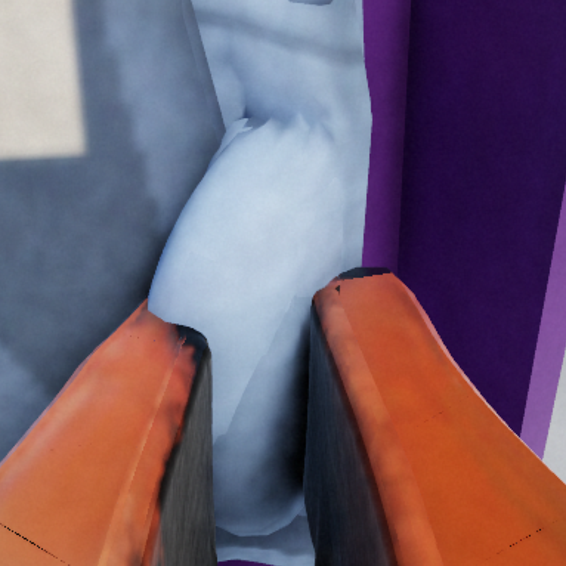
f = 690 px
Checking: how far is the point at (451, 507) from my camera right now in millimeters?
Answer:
About 41 mm
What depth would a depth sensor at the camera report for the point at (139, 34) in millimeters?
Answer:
About 59 mm
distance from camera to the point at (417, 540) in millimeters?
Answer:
About 38 mm
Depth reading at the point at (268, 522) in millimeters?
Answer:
About 74 mm
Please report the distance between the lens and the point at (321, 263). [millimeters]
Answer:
About 67 mm
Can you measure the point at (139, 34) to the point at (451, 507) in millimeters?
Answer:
About 45 mm
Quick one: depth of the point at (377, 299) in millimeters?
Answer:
About 65 mm
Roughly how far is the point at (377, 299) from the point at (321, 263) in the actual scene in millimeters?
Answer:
About 6 mm
